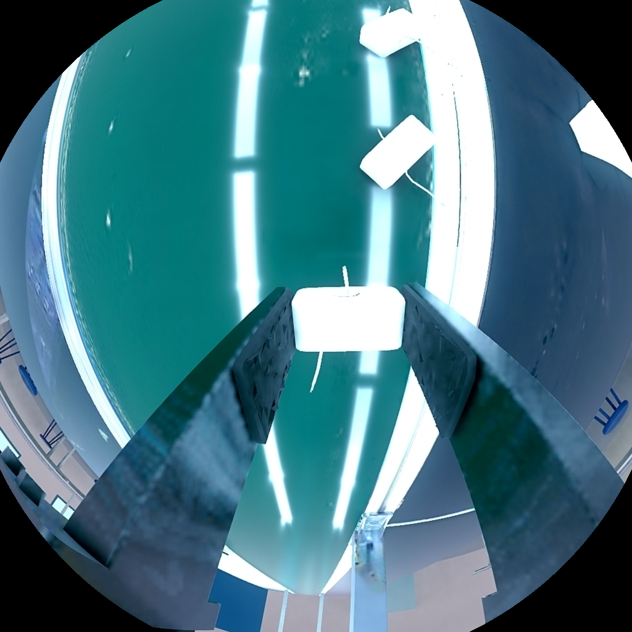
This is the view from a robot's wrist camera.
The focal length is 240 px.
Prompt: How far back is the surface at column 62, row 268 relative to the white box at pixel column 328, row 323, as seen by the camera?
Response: About 6.8 centimetres.

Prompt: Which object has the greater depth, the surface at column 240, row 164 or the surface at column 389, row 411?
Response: My answer is the surface at column 389, row 411.

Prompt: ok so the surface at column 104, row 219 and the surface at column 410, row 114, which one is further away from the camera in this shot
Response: The surface at column 104, row 219 is further away.

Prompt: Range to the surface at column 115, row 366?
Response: I'd say 18.4 centimetres.

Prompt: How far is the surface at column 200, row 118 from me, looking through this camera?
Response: I'd say 10.2 centimetres.

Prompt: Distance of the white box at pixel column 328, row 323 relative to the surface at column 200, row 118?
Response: They're about 14.8 centimetres apart.

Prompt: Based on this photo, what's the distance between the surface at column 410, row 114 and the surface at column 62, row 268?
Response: roughly 32.6 centimetres

